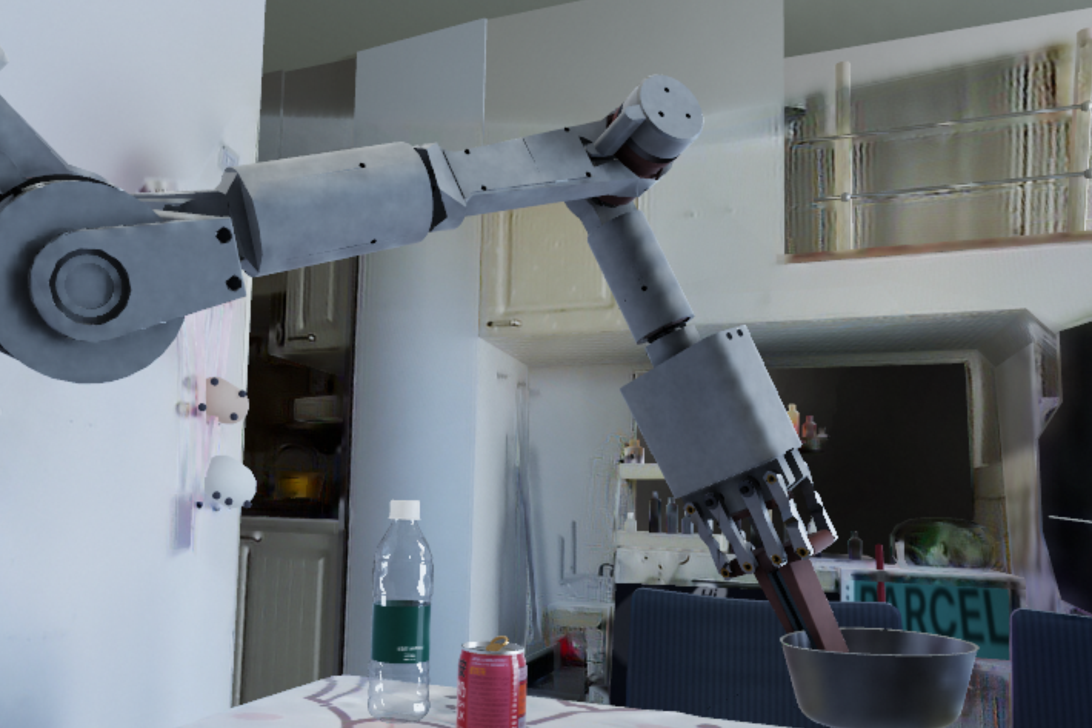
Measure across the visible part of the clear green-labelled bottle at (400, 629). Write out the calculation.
Actual span ≈ 20.2 cm
Edge pixels: (398, 723), (403, 519)
Span in pixels = √((403 − 398)² + (723 − 519)²) = 204 px
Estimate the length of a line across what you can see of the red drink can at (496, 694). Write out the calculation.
Actual span ≈ 6.3 cm
Edge pixels: (457, 694), (525, 695)
Span in pixels = √((525 − 457)² + (695 − 694)²) = 68 px
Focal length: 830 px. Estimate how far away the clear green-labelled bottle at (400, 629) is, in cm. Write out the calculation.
Distance = focal length × actual span ÷ span in pixels = 830 × 20.2 ÷ 204 = 82.2 cm
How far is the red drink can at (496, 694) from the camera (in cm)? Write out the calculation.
Distance = focal length × actual span ÷ span in pixels = 830 × 6.3 ÷ 68 = 76.9 cm
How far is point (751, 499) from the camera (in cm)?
49.9
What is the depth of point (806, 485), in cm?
49.9
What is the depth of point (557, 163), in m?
0.478
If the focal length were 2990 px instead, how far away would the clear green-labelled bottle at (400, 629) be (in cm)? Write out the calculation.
Distance = focal length × actual span ÷ span in pixels = 2990 × 20.2 ÷ 204 = 296.1 cm
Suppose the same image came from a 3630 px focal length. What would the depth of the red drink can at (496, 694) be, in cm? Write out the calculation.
Distance = focal length × actual span ÷ span in pixels = 3630 × 6.3 ÷ 68 = 336.3 cm
